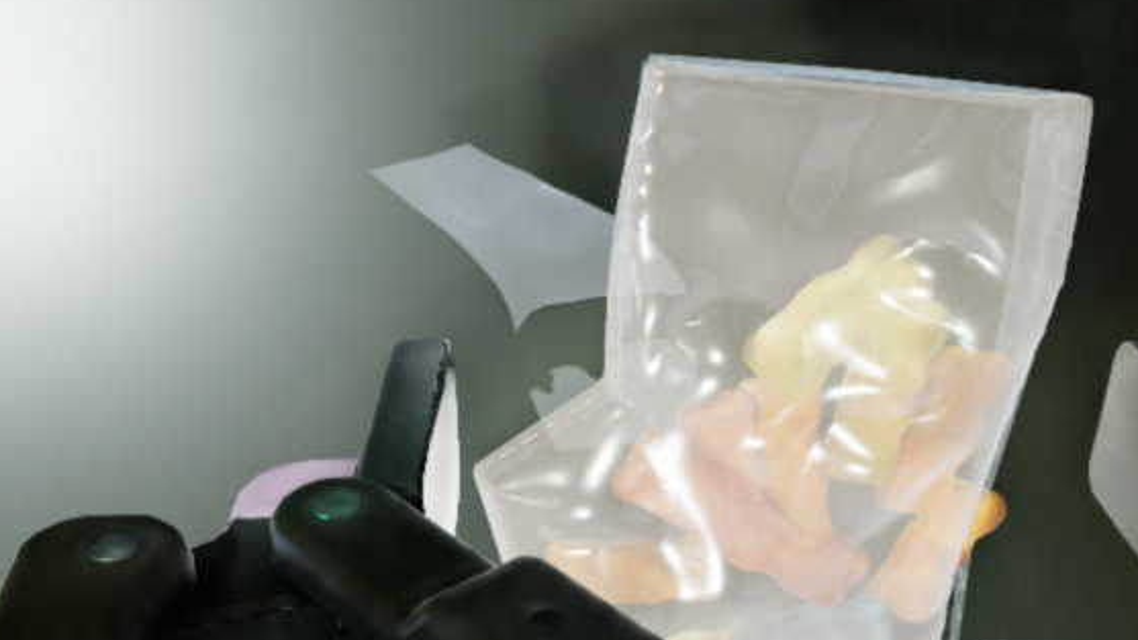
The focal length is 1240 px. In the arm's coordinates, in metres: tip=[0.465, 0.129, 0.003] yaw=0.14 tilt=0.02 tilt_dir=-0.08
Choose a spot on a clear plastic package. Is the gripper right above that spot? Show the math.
Clear plastic package: pixel (763, 501)
Where the gripper would land: (734, 293)
Error right in the image ≈ 0.006 m
Error up in the image ≈ -0.032 m
Image right, in the arm's axes = (cos(yaw), sin(yaw)) = (cos(0.14), sin(0.14)) = (0.990, 0.140)
Image up, in the arm's axes = (-sin(yaw), cos(yaw)) = (-0.140, 0.990)
Move = error right · image right + error up · image up = 0.006 · (0.990, 0.140) + (-0.032) · (-0.140, 0.990) = (0.010, -0.031) m
Goal = tip + move = (0.465, 0.129) + (0.010, -0.031) = (0.475, 0.098) m
Length of the move = √(0.010² + (-0.031)²) = 0.033 m
Lined up (within 0.02 m)? 0.033 ≥ 0.02, so no
